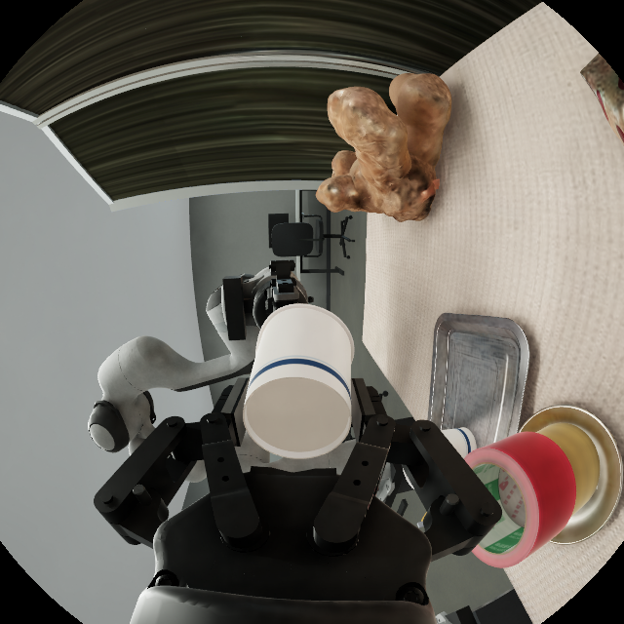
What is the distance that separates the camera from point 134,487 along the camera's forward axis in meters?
0.06

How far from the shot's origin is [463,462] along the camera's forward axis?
3.05 inches

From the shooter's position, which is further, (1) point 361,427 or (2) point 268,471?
(1) point 361,427

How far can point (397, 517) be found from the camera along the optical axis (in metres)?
0.06

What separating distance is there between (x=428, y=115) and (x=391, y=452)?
0.36m

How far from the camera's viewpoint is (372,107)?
0.22 m

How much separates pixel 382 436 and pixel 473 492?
0.144ft

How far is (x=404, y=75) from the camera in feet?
0.80

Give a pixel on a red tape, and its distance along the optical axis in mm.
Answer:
(528, 452), 115 mm

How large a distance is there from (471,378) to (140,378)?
55.8 cm

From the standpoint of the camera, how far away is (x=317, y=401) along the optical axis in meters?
0.12

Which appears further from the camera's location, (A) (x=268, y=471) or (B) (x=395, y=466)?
(B) (x=395, y=466)

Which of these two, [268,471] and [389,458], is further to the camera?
[389,458]

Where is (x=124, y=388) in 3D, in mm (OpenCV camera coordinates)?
(-380, 155, 432)

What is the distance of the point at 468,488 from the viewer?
2.57 inches

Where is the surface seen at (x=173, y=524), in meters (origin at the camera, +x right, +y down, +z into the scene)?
(-0.042, 0.064, 0.055)

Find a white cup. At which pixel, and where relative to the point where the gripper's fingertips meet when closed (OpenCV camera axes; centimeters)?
(309, 370), offset (0.6, -2.1, -3.1)

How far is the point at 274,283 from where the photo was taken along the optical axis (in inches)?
10.35

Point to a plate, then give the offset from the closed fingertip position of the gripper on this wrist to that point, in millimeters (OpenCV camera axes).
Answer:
(542, 420), offset (221, 53, 17)

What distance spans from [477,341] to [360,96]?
1.039 ft

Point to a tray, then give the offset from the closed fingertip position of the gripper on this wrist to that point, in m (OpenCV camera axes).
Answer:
[474,391], offset (0.214, 0.054, 0.137)
